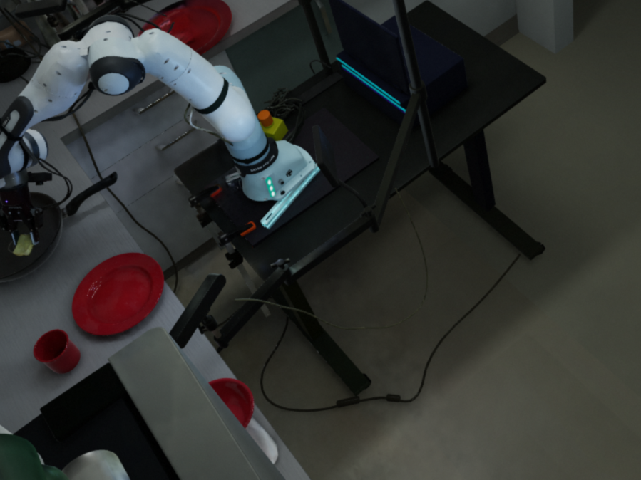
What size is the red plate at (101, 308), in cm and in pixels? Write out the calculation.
Actual span ≈ 25.8 cm
Edge pixels: (75, 322), (160, 266)
Span in the image = √((160 − 75)² + (322 − 266)²) = 102 px
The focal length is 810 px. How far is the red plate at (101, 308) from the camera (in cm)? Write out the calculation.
Depth = focal length × actual span ÷ span in the image = 810 × 25.8 ÷ 102 = 204.9 cm
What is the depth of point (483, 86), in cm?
254.0
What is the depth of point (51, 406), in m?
1.107
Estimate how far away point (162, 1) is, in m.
3.024
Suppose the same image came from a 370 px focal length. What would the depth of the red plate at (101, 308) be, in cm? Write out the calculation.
Depth = focal length × actual span ÷ span in the image = 370 × 25.8 ÷ 102 = 93.6 cm
